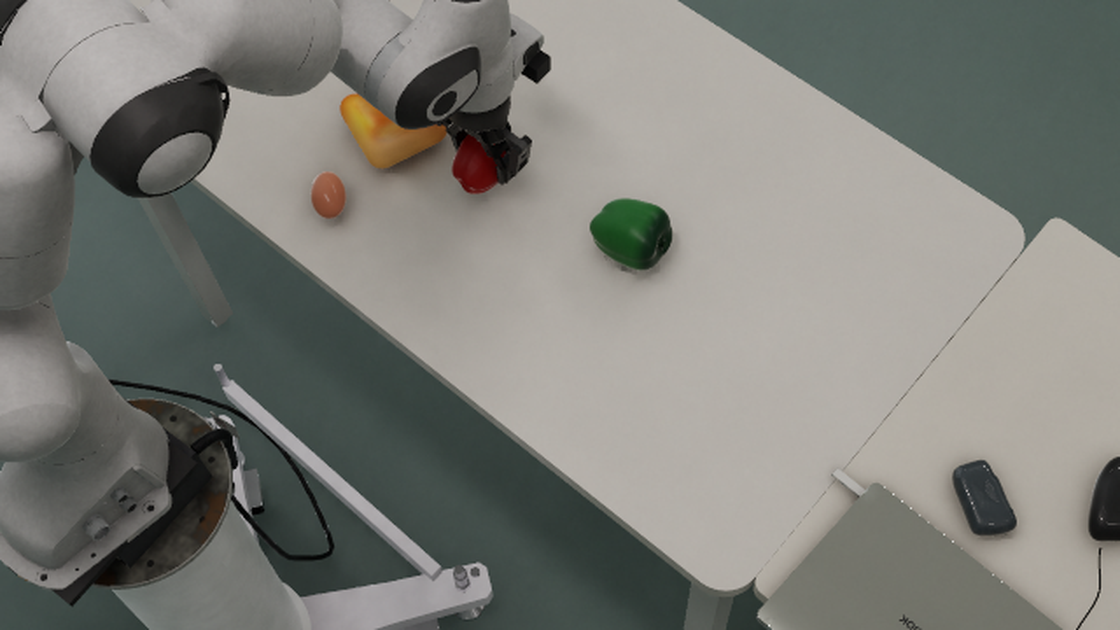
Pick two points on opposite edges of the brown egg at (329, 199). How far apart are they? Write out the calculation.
Actual span: about 5.9 cm
Endpoints: (329, 171), (329, 218)
Apparent span = 218 - 171 = 47 px
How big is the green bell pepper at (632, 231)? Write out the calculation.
Actual span: about 9.4 cm
Endpoints: (596, 213), (668, 249)
Apparent span = sqrt((668 - 596)^2 + (249 - 213)^2) = 80 px
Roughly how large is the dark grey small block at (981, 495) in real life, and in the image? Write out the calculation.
Actual span: about 8.4 cm
Endpoints: (968, 462), (997, 535)
Apparent span = sqrt((997 - 968)^2 + (535 - 462)^2) = 79 px
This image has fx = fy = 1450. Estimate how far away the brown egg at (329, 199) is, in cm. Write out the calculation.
Depth = focal length * actual span / apparent span = 1450 * 5.9 / 47 = 182.0 cm
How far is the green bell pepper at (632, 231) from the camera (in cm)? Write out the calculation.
Depth = focal length * actual span / apparent span = 1450 * 9.4 / 80 = 170.4 cm
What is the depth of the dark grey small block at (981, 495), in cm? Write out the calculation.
Depth = focal length * actual span / apparent span = 1450 * 8.4 / 79 = 154.2 cm
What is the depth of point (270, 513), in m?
2.498
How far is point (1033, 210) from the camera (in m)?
2.720
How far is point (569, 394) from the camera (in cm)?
166.0
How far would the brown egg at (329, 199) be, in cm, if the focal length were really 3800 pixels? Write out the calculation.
Depth = focal length * actual span / apparent span = 3800 * 5.9 / 47 = 477.0 cm
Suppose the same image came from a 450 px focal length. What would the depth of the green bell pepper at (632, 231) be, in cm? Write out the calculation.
Depth = focal length * actual span / apparent span = 450 * 9.4 / 80 = 52.9 cm
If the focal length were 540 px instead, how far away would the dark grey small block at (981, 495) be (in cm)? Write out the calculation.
Depth = focal length * actual span / apparent span = 540 * 8.4 / 79 = 57.4 cm
